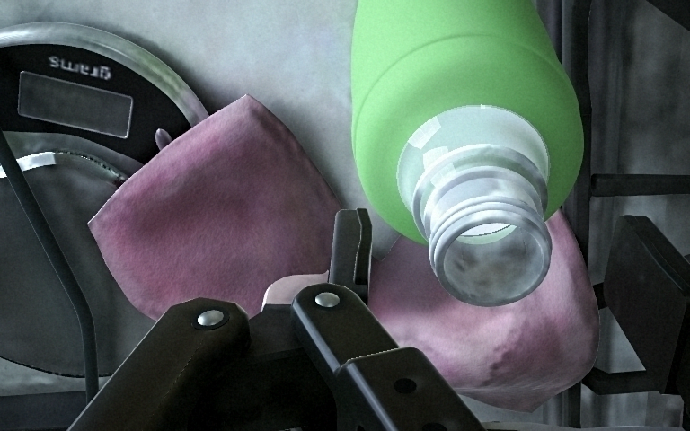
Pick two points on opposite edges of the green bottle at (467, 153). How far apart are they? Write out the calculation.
Physical size ≈ 6.2 cm
Opposite edges: (353, 153), (582, 153)
Size in pixels = 582 - 353 = 229 px
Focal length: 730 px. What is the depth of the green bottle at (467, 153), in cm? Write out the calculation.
Distance from the camera = focal length · physical size / size in pixels = 730 · 6.2 / 229 = 19.8 cm
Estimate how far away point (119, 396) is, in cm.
9.7
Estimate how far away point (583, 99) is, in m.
0.32
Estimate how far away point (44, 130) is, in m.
0.35
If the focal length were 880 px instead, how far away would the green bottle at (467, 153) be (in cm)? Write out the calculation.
Distance from the camera = focal length · physical size / size in pixels = 880 · 6.2 / 229 = 23.8 cm
